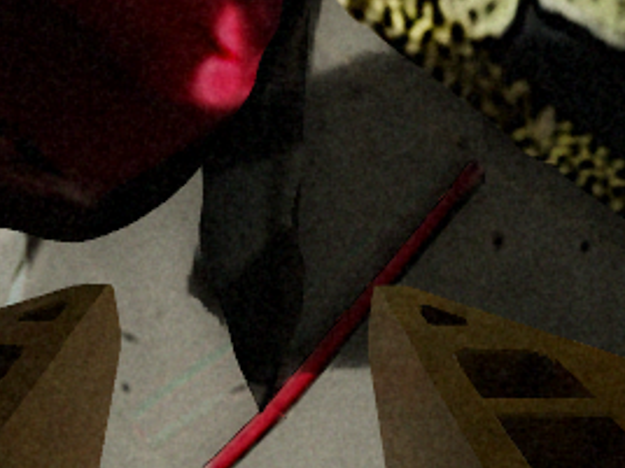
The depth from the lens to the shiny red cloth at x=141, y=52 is 9.9cm.
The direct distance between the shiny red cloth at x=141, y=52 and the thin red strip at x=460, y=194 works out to 6.9cm.
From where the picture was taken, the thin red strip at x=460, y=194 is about 13.1cm away.
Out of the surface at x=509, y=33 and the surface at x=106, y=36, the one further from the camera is the surface at x=509, y=33.
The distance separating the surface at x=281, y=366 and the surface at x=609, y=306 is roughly 7.0cm.
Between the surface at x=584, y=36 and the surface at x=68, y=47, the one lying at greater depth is the surface at x=584, y=36.
